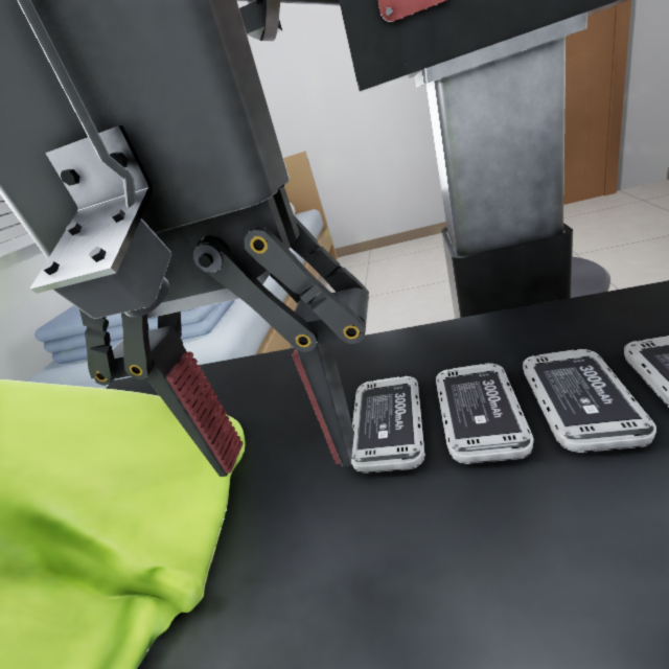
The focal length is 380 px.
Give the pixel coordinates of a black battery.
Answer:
[582, 399]

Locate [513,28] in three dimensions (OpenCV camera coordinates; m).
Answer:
(0.187, -0.319, 0.392)

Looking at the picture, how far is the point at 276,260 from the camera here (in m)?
0.13

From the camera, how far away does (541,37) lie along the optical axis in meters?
0.39

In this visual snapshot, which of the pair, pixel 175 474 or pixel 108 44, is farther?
pixel 175 474

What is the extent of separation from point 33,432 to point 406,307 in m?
1.95

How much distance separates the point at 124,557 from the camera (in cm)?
23.4

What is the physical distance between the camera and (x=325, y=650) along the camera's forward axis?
216 millimetres

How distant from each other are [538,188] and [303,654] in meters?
0.53

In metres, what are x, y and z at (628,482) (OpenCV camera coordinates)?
(0.193, 0.097, 0.247)

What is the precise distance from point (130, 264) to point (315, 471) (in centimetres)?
26.8

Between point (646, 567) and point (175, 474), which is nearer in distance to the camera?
point (646, 567)

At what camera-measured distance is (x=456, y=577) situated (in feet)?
0.75

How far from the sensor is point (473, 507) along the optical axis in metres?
0.26

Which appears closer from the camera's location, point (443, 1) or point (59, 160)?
point (59, 160)

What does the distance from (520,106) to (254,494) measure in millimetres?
506

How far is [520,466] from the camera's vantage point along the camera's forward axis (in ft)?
0.91

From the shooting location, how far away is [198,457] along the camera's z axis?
322 mm
